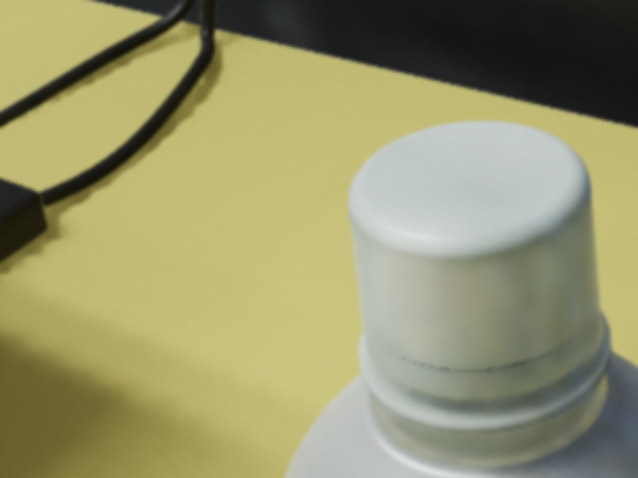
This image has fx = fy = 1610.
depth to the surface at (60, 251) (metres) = 0.541
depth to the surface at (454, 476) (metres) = 0.176
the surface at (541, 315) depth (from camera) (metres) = 0.166
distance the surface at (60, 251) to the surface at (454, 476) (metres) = 0.379
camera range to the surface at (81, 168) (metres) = 0.586
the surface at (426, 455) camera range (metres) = 0.177
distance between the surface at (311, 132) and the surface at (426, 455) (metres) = 0.413
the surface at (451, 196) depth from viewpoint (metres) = 0.167
